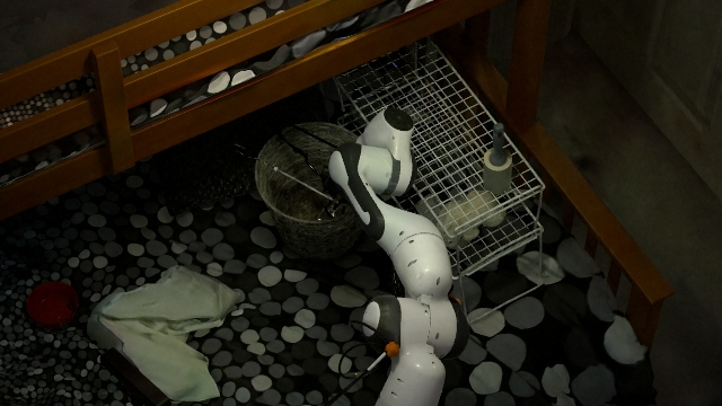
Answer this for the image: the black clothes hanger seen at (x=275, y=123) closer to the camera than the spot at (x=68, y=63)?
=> no
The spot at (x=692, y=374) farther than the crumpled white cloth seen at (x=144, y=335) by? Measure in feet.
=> 3.0 ft
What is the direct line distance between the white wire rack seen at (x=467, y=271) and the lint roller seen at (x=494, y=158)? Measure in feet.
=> 1.1 ft
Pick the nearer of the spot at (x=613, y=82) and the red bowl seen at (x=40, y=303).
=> the red bowl seen at (x=40, y=303)
